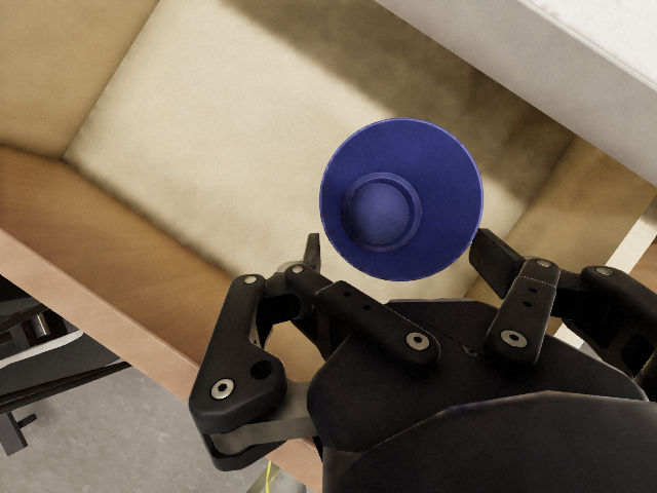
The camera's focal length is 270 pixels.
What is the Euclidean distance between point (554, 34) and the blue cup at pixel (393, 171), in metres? 0.106 m
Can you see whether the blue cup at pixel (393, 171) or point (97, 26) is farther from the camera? point (97, 26)
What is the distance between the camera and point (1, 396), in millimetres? 175 mm
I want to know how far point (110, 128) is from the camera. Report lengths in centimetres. 24.7 cm
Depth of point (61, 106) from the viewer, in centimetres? 22.5 cm
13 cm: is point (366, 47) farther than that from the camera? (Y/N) Y
